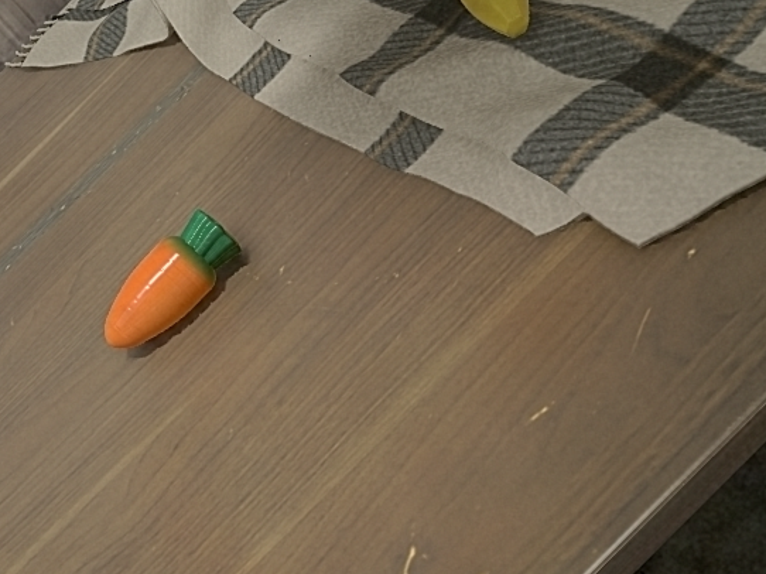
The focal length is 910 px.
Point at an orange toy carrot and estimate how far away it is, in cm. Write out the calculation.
Location: (164, 293)
Edges: (107, 343), (223, 227)
Span in the image = √((223 - 107)² + (343 - 227)²) = 164 px
Physical span ≈ 9.1 cm
Depth = focal length × physical span / span in the image = 910 × 9.1 / 164 = 50.5 cm
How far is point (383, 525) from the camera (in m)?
0.379
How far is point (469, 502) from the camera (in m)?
0.364
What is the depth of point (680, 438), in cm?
33.4
